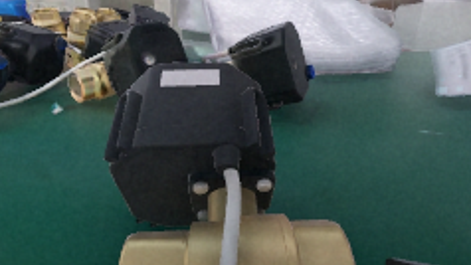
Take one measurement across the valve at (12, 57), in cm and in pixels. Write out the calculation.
True span ≈ 5.8 cm
Endpoints: (10, 82), (16, 23)
Span in pixels = √((16 - 10)² + (82 - 23)²) = 59 px
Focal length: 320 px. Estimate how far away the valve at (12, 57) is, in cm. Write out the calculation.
Depth = focal length × true span / span in pixels = 320 × 5.8 / 59 = 31.5 cm
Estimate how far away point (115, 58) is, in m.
0.260
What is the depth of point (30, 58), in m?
0.312
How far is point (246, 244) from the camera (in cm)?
9.1
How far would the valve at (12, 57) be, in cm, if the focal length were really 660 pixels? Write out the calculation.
Depth = focal length × true span / span in pixels = 660 × 5.8 / 59 = 64.9 cm
